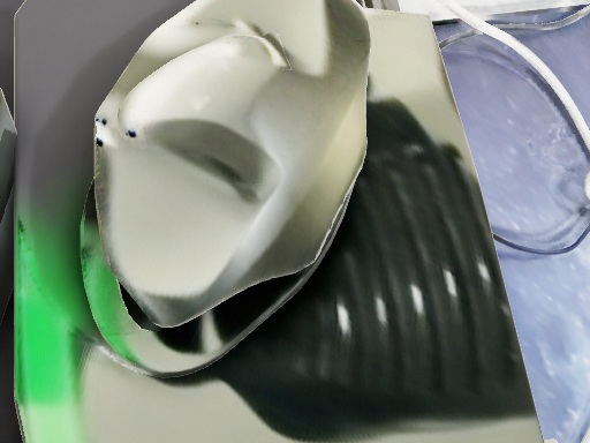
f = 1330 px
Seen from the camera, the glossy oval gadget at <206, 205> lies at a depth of 38.7 cm.
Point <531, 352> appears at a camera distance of 51.9 cm.
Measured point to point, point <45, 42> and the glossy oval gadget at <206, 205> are 11.4 cm apart.
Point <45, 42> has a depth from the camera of 46.4 cm.
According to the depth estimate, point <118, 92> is 41.0 cm from the camera.
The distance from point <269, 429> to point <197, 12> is 13.4 cm.
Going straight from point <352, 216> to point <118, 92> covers 8.4 cm.
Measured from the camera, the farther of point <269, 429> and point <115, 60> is point <115, 60>.
